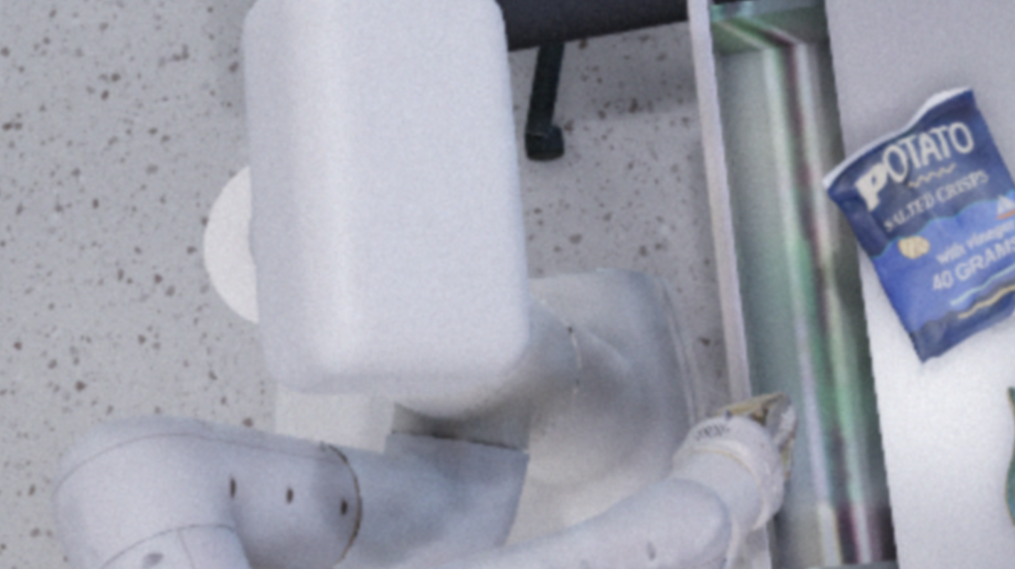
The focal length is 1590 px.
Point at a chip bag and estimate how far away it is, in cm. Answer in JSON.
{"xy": [934, 193], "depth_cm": 126.6}
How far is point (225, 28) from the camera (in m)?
2.428
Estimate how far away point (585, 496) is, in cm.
188.1
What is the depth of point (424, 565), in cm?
129.6
